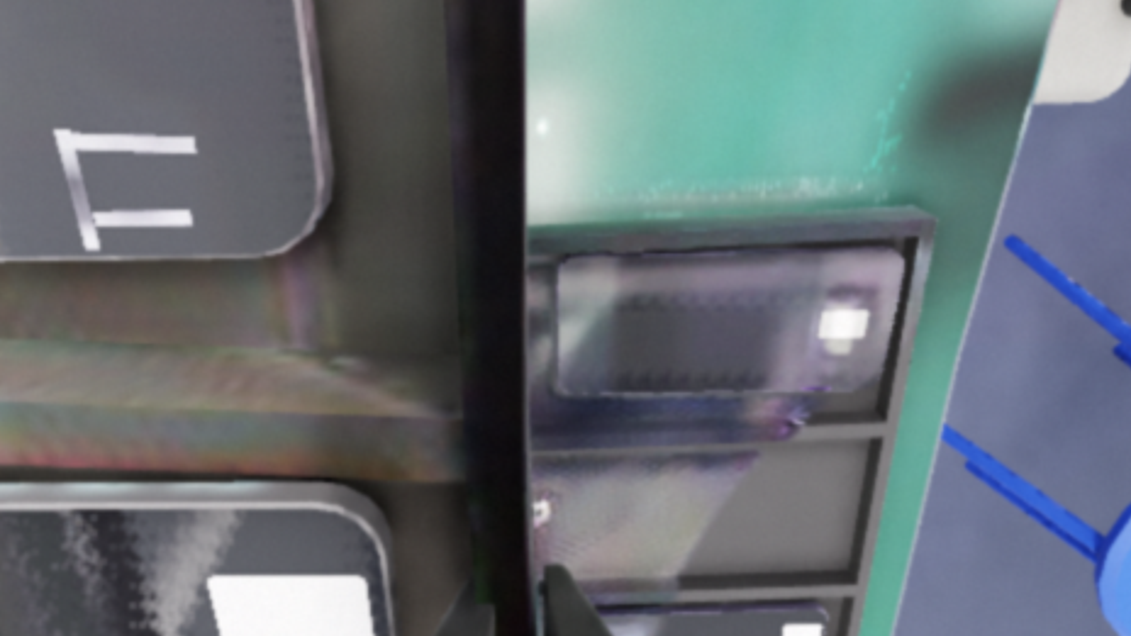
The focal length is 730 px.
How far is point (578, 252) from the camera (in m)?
0.335
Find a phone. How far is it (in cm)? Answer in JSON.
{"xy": [720, 296], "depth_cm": 34.8}
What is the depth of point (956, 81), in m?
0.325
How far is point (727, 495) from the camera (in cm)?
40.4
